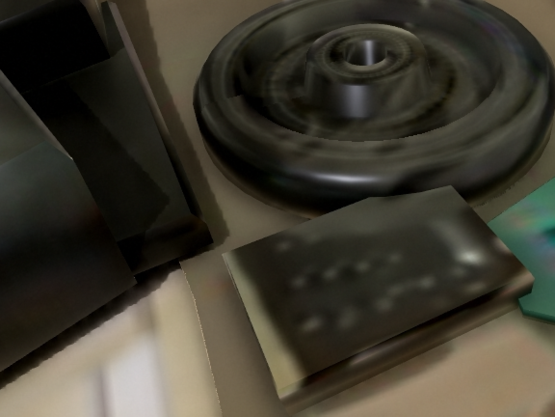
> how about the small black block at (363, 259), is it farther than 30 cm from the camera
no
> So how far away from us is point (102, 152) in this picture?
~17.6 cm
> Could you estimate how far point (400, 347) is from the camera?
~12.6 cm
